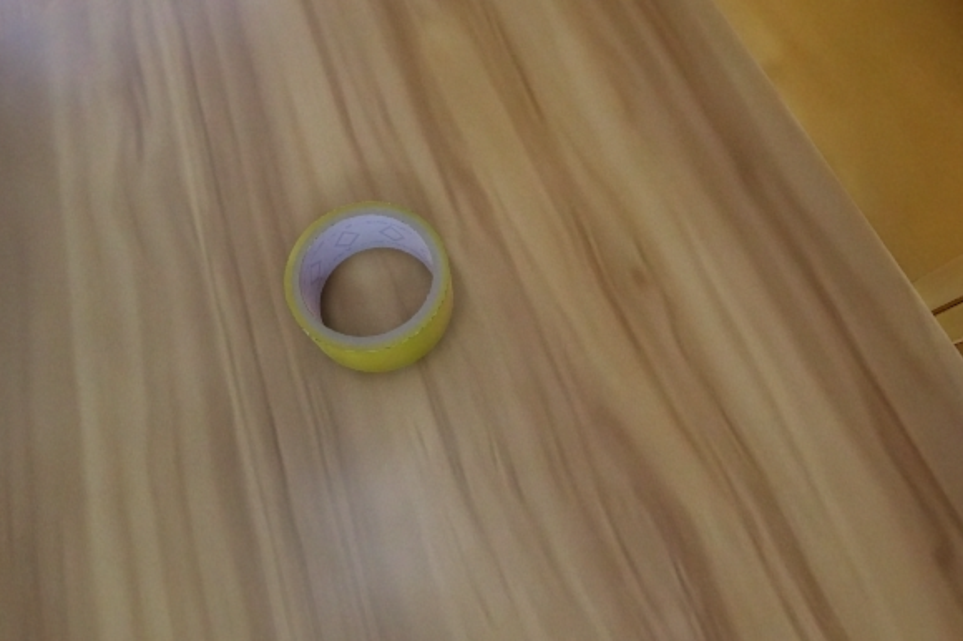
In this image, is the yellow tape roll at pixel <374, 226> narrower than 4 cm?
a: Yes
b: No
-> b
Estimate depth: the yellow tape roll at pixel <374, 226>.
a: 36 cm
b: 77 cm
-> a
